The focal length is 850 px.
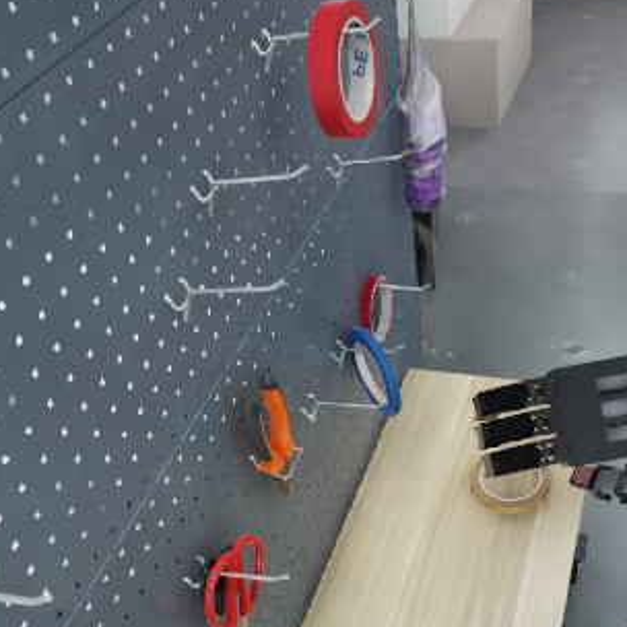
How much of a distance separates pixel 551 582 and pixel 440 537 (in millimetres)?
153

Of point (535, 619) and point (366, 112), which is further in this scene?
point (535, 619)

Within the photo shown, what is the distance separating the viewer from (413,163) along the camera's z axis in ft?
3.794

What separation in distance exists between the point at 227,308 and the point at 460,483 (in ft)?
1.707

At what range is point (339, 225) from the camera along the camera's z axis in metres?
1.010

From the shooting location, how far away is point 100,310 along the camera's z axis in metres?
0.581

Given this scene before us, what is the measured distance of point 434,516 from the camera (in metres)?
1.093

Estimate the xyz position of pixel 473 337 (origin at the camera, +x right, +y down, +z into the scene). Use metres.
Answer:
(0.448, 0.069, 2.387)

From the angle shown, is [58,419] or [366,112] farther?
[366,112]

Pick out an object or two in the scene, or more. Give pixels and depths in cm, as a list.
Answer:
- purple umbrella (417, 81): 111.0 cm
- large red tape (364, 58): 80.2 cm
- tan brown tape (512, 504): 107.4 cm
- blue tape (376, 397): 105.1 cm

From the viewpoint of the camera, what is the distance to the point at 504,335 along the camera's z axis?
2373mm

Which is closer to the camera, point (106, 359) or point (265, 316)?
point (106, 359)

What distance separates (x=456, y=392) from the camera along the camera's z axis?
128.3 cm

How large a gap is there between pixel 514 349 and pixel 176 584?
1751mm

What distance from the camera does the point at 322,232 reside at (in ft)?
3.156

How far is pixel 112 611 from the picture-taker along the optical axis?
0.613m

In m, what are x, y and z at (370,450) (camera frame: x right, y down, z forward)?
(0.082, 0.198, 1.213)

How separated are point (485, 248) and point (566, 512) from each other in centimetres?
174.9
